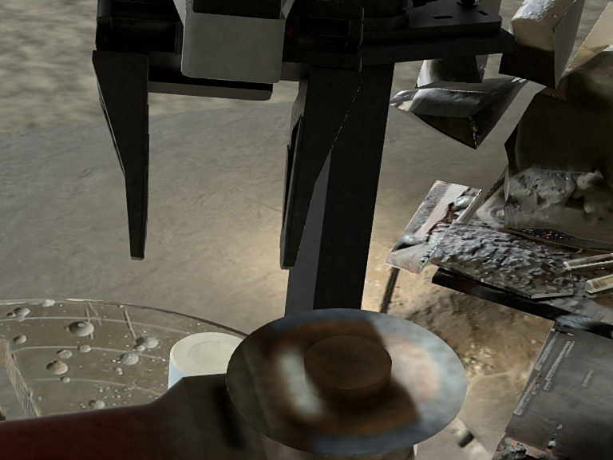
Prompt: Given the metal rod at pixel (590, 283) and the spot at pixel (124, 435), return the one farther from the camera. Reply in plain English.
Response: Farther: the metal rod at pixel (590, 283)

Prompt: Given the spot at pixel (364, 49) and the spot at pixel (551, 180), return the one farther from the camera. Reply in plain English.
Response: Farther: the spot at pixel (551, 180)

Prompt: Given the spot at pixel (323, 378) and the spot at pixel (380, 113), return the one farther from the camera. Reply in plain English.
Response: Farther: the spot at pixel (380, 113)

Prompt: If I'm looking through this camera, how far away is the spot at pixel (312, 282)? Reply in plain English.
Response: 101.0 cm or so.

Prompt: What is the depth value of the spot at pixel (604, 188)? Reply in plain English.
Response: Somewhere near 111.0 cm.

